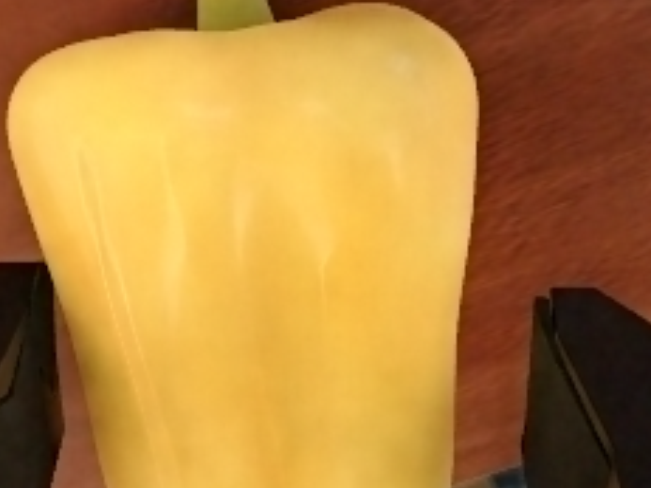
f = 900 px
Relative to the camera, the yellow bell pepper located at (207, 196) sits at a depth of 75 millimetres.
Relative to the camera, point (190, 102) sits at a depth of 73 millimetres.
Relative to the camera, point (184, 232) sits at a depth of 76 millimetres.
